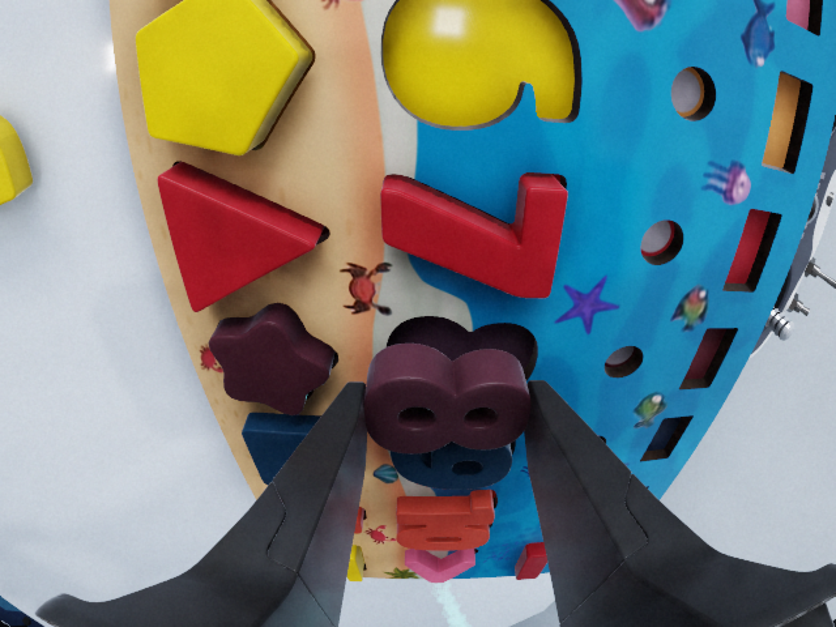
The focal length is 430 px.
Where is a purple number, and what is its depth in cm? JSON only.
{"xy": [487, 382], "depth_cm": 9.0}
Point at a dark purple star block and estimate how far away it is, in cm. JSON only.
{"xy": [263, 372], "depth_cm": 10.7}
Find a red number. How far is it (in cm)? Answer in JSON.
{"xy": [534, 252], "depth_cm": 8.7}
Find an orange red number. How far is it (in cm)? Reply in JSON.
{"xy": [436, 534], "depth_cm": 15.7}
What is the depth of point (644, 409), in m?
0.125
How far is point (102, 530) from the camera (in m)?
0.152
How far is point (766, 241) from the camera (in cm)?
9.3
